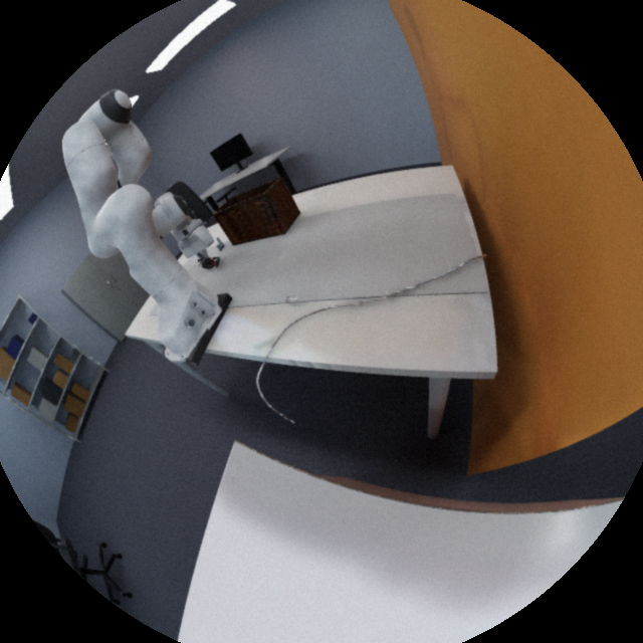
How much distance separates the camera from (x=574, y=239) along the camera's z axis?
14.5 centimetres

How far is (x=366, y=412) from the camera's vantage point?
1.023 metres

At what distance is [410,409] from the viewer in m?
0.950

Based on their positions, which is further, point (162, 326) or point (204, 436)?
point (204, 436)

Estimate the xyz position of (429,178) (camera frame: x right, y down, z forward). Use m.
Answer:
(0.356, -0.472, 0.645)

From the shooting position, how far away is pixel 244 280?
2.131ft

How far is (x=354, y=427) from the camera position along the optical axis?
3.283ft

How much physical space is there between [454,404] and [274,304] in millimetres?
847

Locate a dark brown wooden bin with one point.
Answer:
[259,207]

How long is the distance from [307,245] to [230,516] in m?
0.634

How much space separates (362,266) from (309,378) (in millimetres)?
881

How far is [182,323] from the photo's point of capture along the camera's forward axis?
503 mm

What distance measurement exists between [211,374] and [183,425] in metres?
0.433

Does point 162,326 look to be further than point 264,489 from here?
Yes

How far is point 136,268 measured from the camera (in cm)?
41.2

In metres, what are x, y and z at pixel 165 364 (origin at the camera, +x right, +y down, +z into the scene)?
(-1.466, 0.401, 1.919)

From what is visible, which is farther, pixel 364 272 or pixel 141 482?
pixel 141 482

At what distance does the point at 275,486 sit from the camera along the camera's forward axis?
0.296 metres
